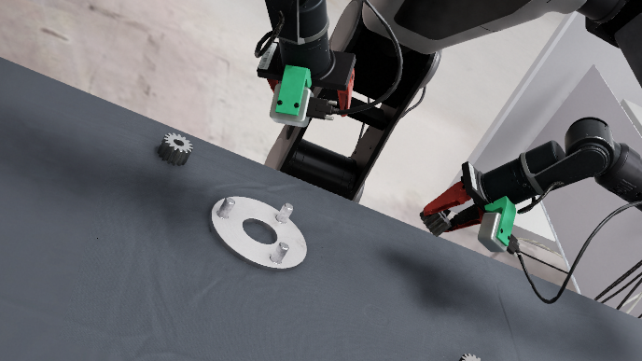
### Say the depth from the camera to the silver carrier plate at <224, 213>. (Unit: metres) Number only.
1.21

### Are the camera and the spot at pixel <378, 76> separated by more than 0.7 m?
yes

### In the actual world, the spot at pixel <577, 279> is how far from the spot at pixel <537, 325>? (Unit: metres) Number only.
1.44

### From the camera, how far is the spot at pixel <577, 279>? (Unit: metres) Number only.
2.76

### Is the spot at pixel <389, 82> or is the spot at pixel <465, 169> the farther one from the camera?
spot at pixel <389, 82>

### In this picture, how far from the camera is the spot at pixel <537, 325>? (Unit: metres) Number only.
1.39

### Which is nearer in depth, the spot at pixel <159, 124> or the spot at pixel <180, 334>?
spot at pixel <180, 334>

